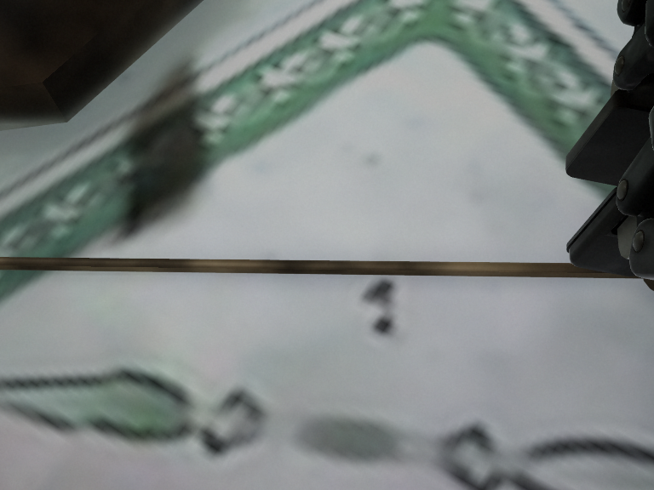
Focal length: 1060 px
The spot at 616,277 is at a depth of thirty-four centimetres.
The spot at 609,139 sits thirty centimetres from the camera.
Along the camera's viewing axis, the spot at 116,55 is thirty-nine centimetres out.
The spot at 623,89 and the spot at 609,139 are two centimetres apart.
The distance from the camera to the spot at 623,89 is twenty-nine centimetres.
